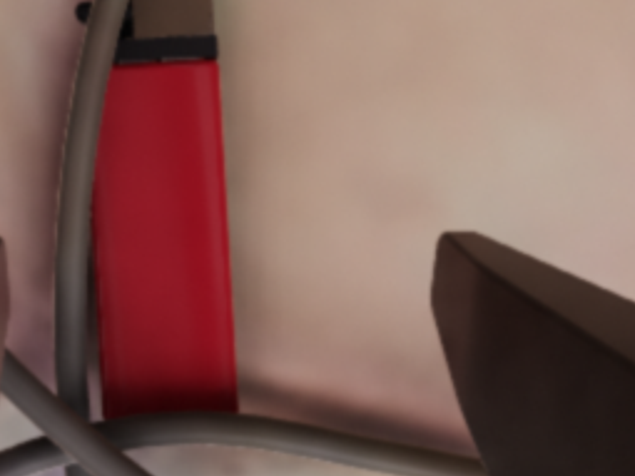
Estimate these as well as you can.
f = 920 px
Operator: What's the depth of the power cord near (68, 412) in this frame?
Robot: The scene depth at the power cord near (68, 412) is 14.1 cm.
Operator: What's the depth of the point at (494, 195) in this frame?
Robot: The scene depth at the point at (494, 195) is 17.4 cm.
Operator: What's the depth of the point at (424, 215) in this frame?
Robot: The scene depth at the point at (424, 215) is 17.2 cm.
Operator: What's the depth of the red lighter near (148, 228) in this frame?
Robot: The scene depth at the red lighter near (148, 228) is 15.3 cm.
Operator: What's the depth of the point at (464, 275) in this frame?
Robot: The scene depth at the point at (464, 275) is 10.5 cm.
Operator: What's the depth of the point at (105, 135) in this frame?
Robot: The scene depth at the point at (105, 135) is 15.1 cm.
